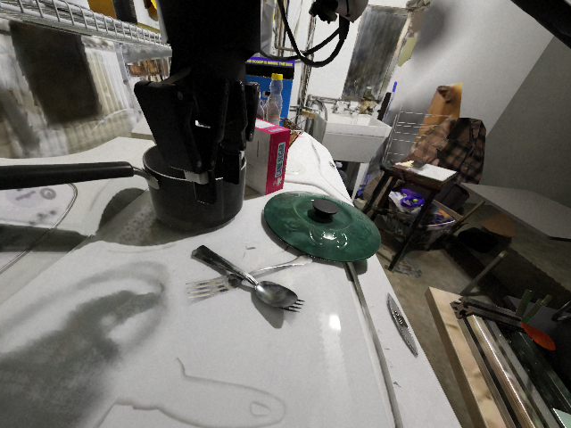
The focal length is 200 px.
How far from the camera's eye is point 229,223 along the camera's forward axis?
387 millimetres

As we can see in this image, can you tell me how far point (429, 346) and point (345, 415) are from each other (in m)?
1.393

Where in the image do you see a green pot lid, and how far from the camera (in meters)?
(310, 225), 0.381 meters

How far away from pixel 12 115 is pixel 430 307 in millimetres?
1118

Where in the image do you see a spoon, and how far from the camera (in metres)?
[279,294], 0.268 metres

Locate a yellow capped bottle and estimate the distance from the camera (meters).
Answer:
[275, 97], 0.682 meters

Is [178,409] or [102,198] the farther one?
[102,198]

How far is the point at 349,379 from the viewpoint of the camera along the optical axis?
0.214 meters

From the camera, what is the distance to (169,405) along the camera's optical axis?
166 mm

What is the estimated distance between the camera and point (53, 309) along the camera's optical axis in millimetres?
204

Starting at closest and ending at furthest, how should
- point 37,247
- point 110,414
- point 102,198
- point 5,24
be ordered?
point 110,414 → point 37,247 → point 102,198 → point 5,24

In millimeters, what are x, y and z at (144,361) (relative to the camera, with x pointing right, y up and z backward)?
(-141, -146, -186)

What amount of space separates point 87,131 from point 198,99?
82.9 centimetres

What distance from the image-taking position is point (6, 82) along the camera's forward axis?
409 millimetres

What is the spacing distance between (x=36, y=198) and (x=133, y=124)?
0.827 meters

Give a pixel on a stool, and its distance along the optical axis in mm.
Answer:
(440,176), 1340 mm

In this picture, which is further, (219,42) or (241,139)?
(241,139)

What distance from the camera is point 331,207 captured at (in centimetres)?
42.1

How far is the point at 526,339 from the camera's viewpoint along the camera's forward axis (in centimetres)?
42.9

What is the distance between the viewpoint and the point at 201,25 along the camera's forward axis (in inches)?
4.58

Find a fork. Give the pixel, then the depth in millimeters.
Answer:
[235,280], 280 millimeters

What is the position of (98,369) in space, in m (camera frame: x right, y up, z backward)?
(-0.179, -0.147, -0.173)
